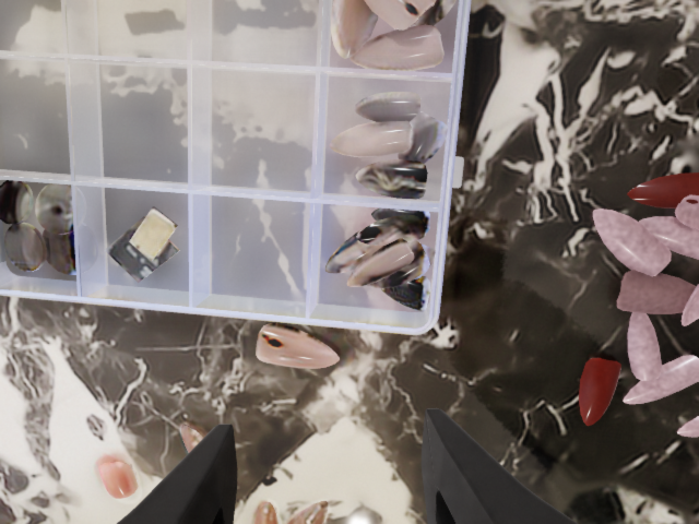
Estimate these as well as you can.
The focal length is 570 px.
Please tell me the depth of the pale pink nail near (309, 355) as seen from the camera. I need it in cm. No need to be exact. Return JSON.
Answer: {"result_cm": 17}
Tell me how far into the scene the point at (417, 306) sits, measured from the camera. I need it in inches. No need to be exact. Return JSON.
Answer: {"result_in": 6}
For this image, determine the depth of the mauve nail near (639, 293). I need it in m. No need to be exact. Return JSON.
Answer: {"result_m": 0.16}
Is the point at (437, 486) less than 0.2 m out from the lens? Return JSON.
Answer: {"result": true}
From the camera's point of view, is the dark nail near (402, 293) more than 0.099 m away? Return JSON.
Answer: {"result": true}
